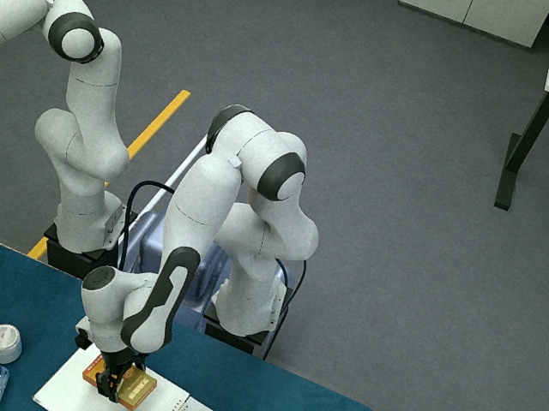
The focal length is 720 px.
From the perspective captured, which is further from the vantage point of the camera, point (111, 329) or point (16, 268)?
point (16, 268)

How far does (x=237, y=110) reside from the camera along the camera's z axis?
1.380 metres

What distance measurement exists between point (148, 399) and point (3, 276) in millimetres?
516

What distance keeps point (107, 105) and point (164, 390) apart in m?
0.685

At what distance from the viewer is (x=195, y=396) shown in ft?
5.675

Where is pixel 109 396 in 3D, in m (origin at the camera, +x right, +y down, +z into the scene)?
(-0.367, 0.426, 1.604)

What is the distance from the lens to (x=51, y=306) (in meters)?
1.831

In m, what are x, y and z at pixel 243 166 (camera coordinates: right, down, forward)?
(-0.058, -0.073, 1.346)

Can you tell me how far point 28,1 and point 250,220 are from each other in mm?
647

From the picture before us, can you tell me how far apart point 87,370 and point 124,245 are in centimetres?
36.7

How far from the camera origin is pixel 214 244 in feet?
6.662

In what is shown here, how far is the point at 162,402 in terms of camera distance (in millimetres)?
1698

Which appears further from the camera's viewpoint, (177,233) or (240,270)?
(240,270)

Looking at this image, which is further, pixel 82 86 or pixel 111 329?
pixel 82 86

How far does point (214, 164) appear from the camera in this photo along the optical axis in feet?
4.308

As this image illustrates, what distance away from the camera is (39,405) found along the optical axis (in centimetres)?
164.5

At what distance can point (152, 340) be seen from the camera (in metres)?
1.399

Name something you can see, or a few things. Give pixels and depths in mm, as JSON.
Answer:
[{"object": "round container", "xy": [13, 354], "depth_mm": 1685}]
